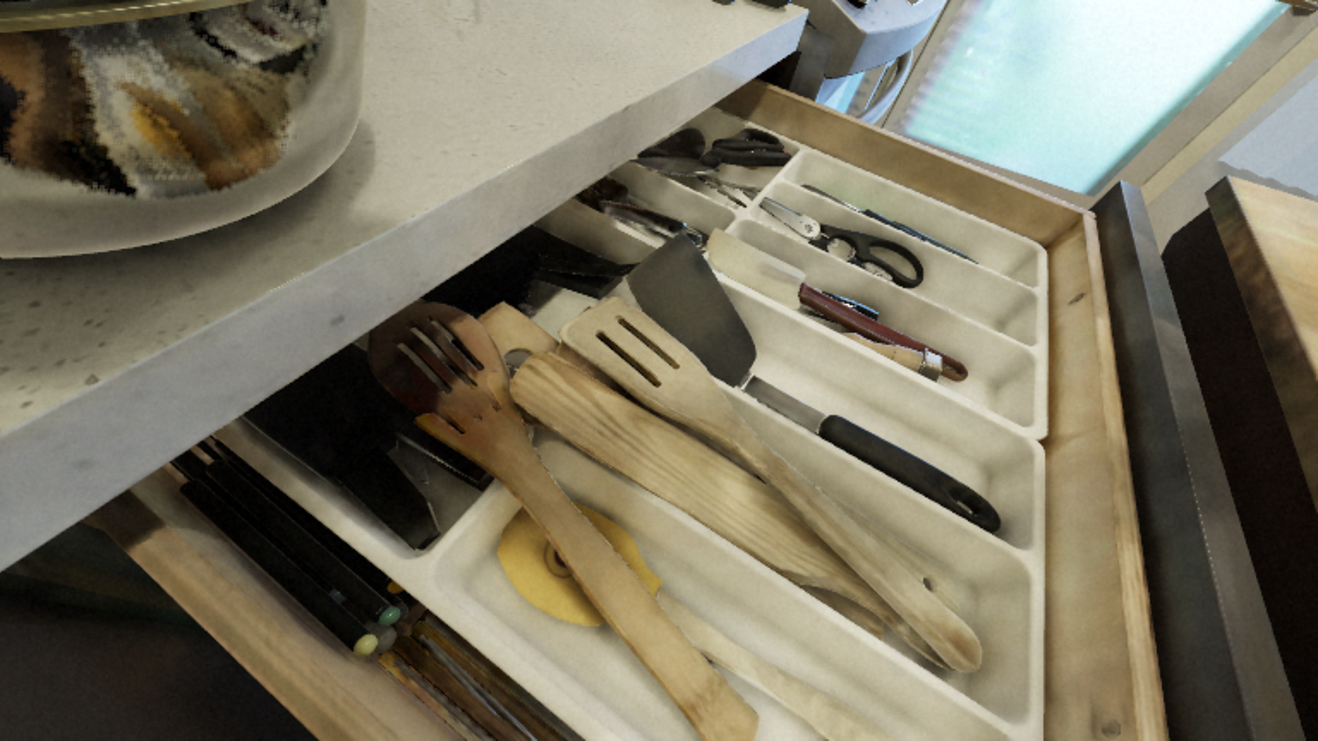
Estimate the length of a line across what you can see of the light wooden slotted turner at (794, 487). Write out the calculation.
True size ~ 29.2 cm
Edge pixels: (585, 311), (979, 642)
Size in pixels = sqrt((979 - 585)**2 + (642 - 311)**2) = 515 px
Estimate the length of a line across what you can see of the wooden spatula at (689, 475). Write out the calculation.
True size ~ 24.1 cm
Edge pixels: (519, 368), (883, 598)
Size in pixels = sqrt((883 - 519)**2 + (598 - 368)**2) = 431 px
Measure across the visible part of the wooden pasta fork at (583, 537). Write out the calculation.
True size ~ 20.9 cm
Edge pixels: (476, 418), (757, 728)
Size in pixels = sqrt((757 - 476)**2 + (728 - 418)**2) = 418 px
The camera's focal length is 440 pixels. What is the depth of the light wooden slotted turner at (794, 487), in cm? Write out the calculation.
Depth = focal length * true size / size in pixels = 440 * 29.2 / 515 = 24.9 cm
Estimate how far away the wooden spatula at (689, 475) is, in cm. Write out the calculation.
Depth = focal length * true size / size in pixels = 440 * 24.1 / 431 = 24.6 cm
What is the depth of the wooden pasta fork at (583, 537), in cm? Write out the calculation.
Depth = focal length * true size / size in pixels = 440 * 20.9 / 418 = 22.0 cm
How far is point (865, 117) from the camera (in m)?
0.659
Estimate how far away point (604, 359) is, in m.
0.261
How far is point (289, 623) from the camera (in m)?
0.159
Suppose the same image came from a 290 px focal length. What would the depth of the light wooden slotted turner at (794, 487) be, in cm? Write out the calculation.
Depth = focal length * true size / size in pixels = 290 * 29.2 / 515 = 16.4 cm
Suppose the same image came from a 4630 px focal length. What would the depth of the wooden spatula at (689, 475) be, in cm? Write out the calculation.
Depth = focal length * true size / size in pixels = 4630 * 24.1 / 431 = 258.9 cm
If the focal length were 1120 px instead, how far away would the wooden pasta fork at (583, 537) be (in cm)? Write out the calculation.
Depth = focal length * true size / size in pixels = 1120 * 20.9 / 418 = 56.0 cm
